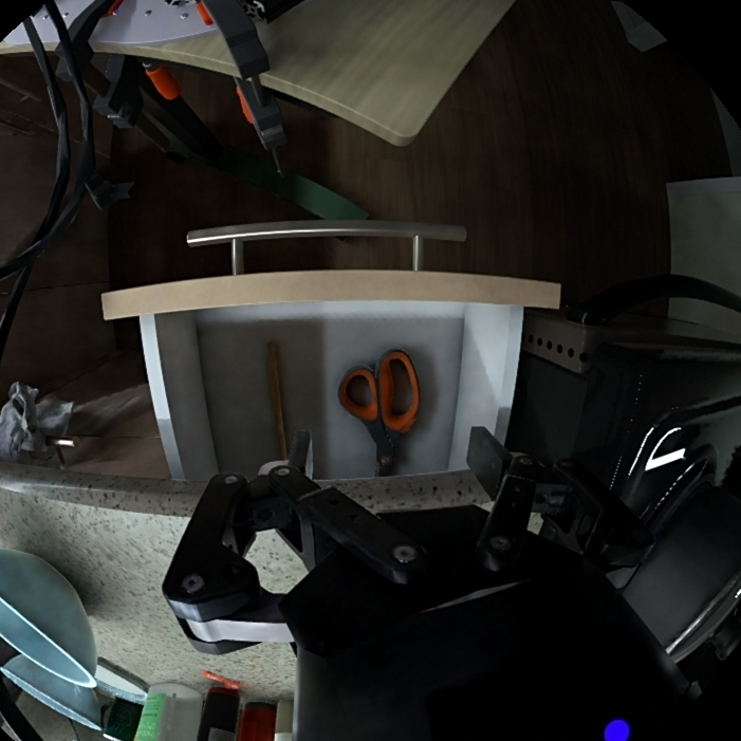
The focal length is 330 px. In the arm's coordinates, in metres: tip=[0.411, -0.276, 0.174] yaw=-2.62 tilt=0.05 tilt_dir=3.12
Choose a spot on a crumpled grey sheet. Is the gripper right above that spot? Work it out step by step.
Crumpled grey sheet: pixel (7, 443)
Spot straight below the gripper: (361, 374)
Offset right in the picture ≈ -0.377 m
Offset up in the picture ≈ -0.048 m
Picture right, in the arm's axes = (cos(yaw), sin(yaw)) = (cos(-2.62), sin(-2.62)) = (-0.867, -0.498)
Picture up, in the arm's axes = (-sin(yaw), cos(yaw)) = (0.498, -0.867)
Move = offset right × picture right + offset up × picture up = -0.377 × (-0.867, -0.498) + (-0.048) × (0.498, -0.867) = (0.303, 0.229) m
Goal = tip + move = (0.411, -0.276) + (0.303, 0.229) = (0.714, -0.047) m
Distance to move = √(0.303² + 0.229²) = 0.380 m
Lined up (within 0.02 m)? 0.380 ≥ 0.02, so no
